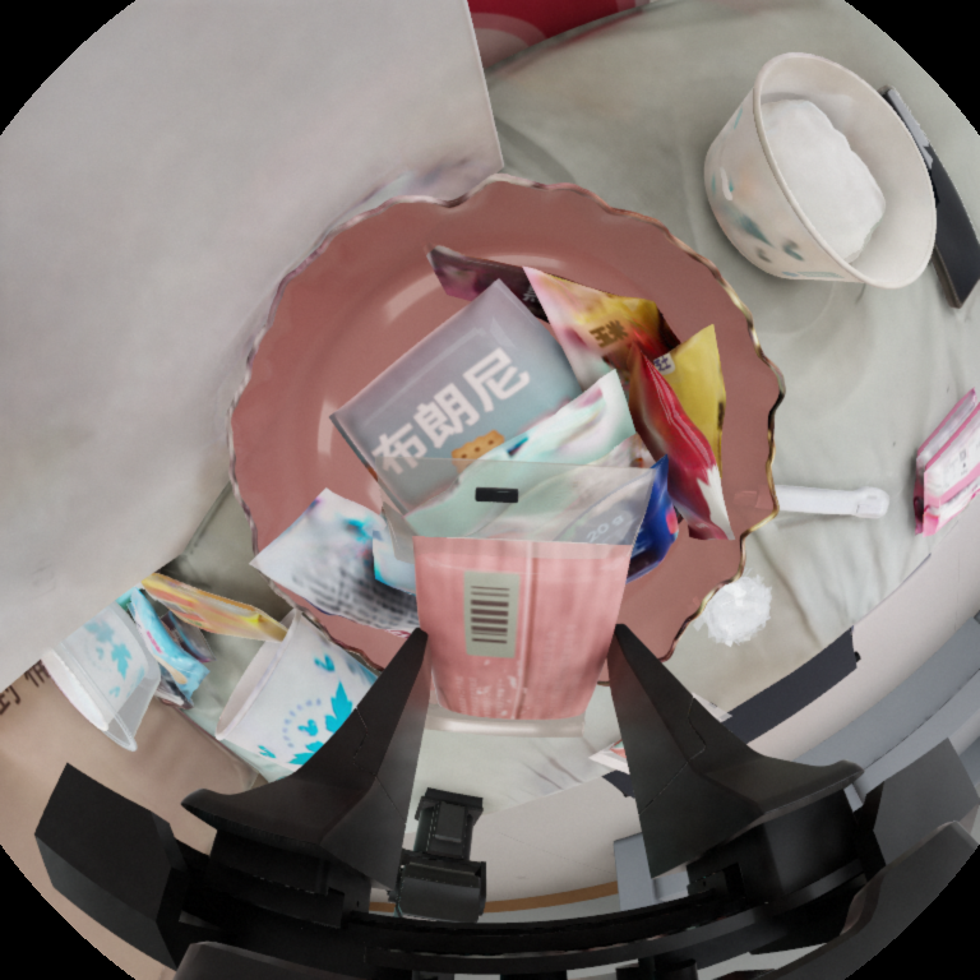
* **left-right and up-down from the tool axis to the red snack pack at (682,438):** right 63 mm, then up 42 mm
* **Tool tip up/down in camera frame to the grey snack pack at (428,406):** up
* **end effector approach distance the red snack pack at (682,438):** 53 mm
* **lateral move to align with the grey snack pack at (428,406):** left 32 mm
